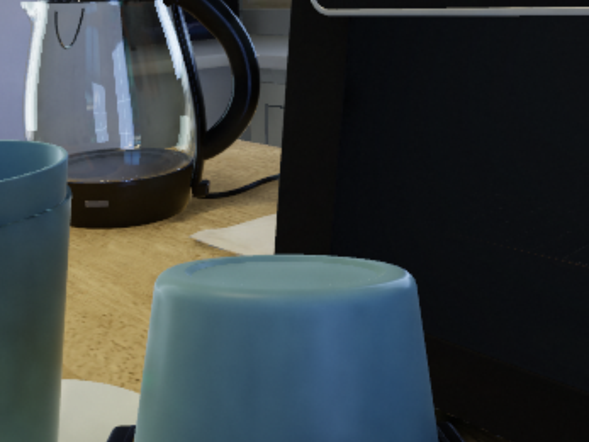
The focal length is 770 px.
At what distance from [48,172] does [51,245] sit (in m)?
0.03

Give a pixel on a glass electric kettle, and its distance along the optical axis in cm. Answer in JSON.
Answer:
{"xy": [102, 28], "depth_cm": 61.4}

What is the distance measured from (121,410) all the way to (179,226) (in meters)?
0.33

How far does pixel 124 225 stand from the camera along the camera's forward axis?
66.4 cm

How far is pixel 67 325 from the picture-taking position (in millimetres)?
477

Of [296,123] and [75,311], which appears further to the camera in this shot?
[75,311]

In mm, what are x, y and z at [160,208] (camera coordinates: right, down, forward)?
(-119, -12, 675)

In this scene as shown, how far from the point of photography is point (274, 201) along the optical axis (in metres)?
0.74

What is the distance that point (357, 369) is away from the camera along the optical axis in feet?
0.44

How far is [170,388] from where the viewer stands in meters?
0.14

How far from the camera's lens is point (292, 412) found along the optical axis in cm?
13.2

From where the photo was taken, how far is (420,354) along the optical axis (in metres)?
0.15

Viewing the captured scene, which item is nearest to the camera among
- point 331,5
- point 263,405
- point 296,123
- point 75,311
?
point 263,405

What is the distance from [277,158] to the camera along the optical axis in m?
0.92

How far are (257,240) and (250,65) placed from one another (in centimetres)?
16.3

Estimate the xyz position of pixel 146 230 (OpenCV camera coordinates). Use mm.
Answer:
(-128, 8, 660)

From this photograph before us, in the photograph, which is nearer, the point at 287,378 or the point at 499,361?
the point at 287,378

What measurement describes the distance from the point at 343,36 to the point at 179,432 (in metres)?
0.27
